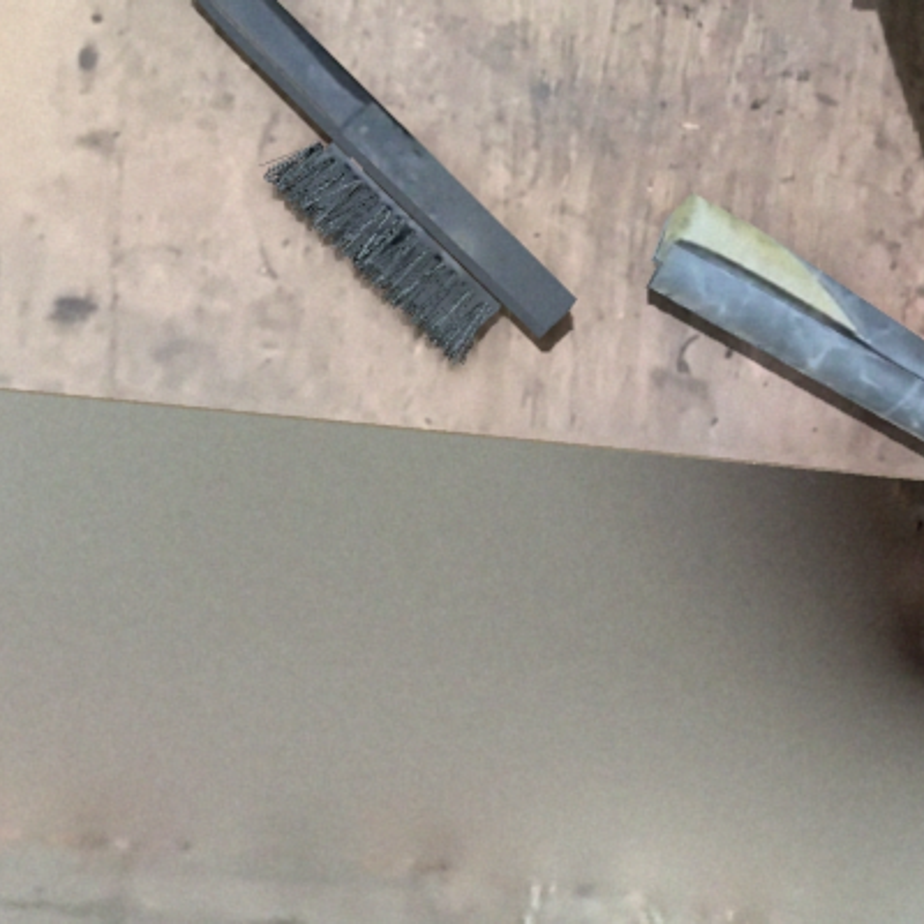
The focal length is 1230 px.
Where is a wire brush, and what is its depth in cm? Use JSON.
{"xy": [259, 33], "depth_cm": 48.3}
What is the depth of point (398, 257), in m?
0.487
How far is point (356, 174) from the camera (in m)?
0.493
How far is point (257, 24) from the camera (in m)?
0.483
